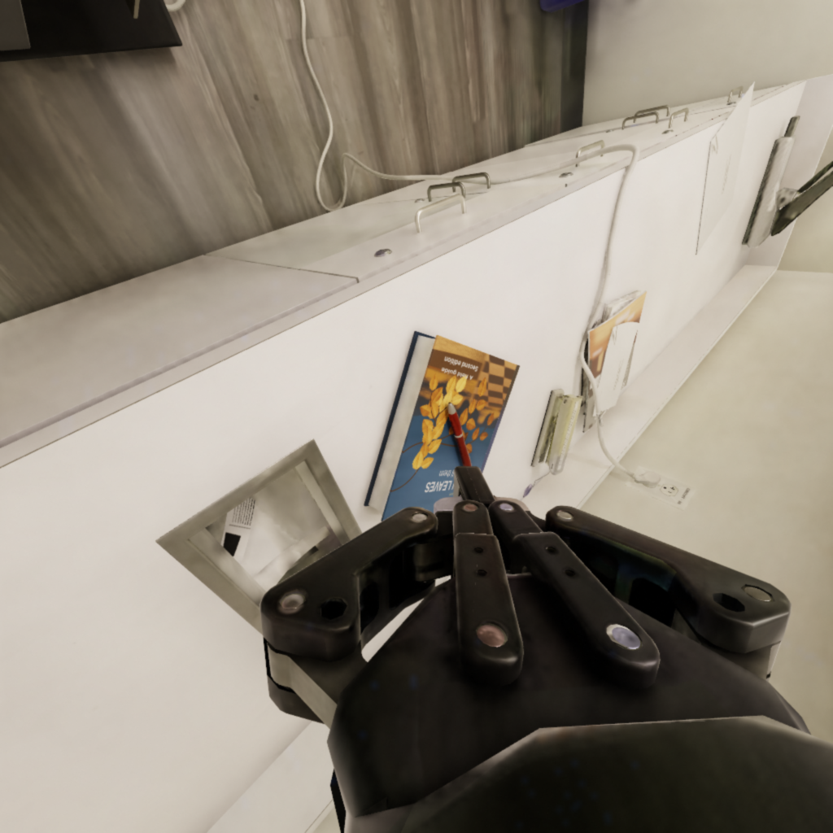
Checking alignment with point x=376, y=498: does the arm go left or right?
left
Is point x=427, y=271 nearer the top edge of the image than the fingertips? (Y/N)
Y
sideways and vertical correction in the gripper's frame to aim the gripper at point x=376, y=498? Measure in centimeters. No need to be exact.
left by 7 cm, down by 15 cm
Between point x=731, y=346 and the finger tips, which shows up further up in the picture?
point x=731, y=346
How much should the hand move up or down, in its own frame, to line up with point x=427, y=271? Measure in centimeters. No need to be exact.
up by 13 cm
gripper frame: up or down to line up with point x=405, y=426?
down
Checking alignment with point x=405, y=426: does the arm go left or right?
left
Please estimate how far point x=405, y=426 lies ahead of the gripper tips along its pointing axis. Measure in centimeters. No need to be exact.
around 27 cm
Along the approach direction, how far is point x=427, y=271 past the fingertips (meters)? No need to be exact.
around 0.28 m
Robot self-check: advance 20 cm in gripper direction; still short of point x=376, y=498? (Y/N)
Y
